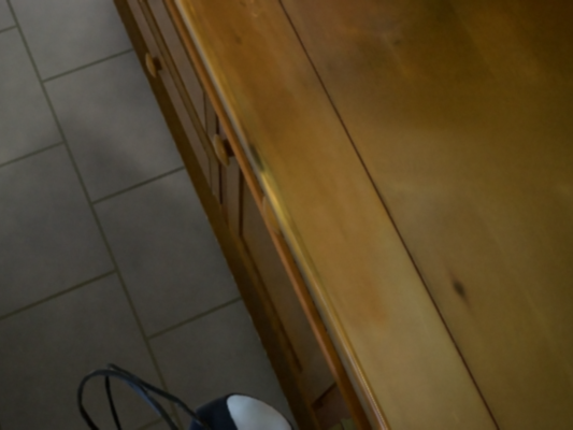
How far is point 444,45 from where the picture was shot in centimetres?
71.1

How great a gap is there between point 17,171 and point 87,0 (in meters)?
0.42

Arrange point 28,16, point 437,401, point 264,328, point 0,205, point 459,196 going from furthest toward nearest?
point 28,16
point 0,205
point 264,328
point 459,196
point 437,401

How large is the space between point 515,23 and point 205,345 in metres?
0.92

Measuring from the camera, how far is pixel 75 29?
5.416 ft

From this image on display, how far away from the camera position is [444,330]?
623mm

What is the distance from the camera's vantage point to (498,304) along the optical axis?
634mm

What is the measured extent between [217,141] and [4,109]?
75.9 centimetres

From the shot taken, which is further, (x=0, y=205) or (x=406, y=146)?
(x=0, y=205)

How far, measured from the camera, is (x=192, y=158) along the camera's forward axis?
1511 millimetres

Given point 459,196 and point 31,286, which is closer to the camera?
point 459,196

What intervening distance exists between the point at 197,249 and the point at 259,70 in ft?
2.81

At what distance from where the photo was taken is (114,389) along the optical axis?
1.41 m

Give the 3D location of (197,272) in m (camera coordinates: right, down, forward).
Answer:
(-0.176, 0.114, 1.494)

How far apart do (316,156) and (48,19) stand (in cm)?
119.0

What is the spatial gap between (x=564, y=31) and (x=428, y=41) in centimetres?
13.5

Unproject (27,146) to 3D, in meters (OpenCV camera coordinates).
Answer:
(-0.533, -0.141, 1.556)

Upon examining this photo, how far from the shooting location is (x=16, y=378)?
140.6cm

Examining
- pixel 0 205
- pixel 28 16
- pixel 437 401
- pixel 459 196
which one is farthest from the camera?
pixel 28 16

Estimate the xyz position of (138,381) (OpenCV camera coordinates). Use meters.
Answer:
(-0.122, 0.137, 0.623)

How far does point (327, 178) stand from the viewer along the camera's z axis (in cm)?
66.0

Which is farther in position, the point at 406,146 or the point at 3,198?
the point at 3,198

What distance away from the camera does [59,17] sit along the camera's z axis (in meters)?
1.66
